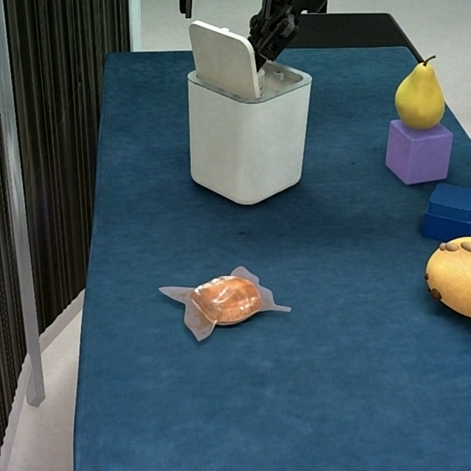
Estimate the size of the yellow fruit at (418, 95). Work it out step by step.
Real size ≈ 8.8 cm
Edges: (413, 70), (425, 128)
Size in pixels = sqrt((425 - 413)^2 + (128 - 70)^2) = 59 px
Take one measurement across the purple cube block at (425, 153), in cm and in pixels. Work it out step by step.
Real size ≈ 9.6 cm
Edges: (387, 150), (450, 155)
Size in pixels = sqrt((450 - 387)^2 + (155 - 150)^2) = 63 px
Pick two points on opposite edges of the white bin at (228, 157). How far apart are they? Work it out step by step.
Real size ≈ 16.7 cm
Edges: (189, 111), (307, 115)
Size in pixels = sqrt((307 - 189)^2 + (115 - 111)^2) = 118 px
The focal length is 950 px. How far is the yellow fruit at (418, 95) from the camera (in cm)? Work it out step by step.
Depth = focal length * real size / size in pixels = 950 * 8.8 / 59 = 141.7 cm
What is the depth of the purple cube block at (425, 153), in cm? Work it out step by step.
Depth = focal length * real size / size in pixels = 950 * 9.6 / 63 = 144.8 cm
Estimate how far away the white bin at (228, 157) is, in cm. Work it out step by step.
Depth = focal length * real size / size in pixels = 950 * 16.7 / 118 = 134.4 cm
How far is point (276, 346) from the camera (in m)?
1.09
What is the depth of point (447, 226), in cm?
127.4
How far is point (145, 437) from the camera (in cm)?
95.7
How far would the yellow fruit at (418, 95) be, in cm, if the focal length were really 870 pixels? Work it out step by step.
Depth = focal length * real size / size in pixels = 870 * 8.8 / 59 = 129.8 cm
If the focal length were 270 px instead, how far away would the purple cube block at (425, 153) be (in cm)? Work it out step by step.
Depth = focal length * real size / size in pixels = 270 * 9.6 / 63 = 41.1 cm
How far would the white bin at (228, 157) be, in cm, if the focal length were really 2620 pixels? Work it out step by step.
Depth = focal length * real size / size in pixels = 2620 * 16.7 / 118 = 370.8 cm
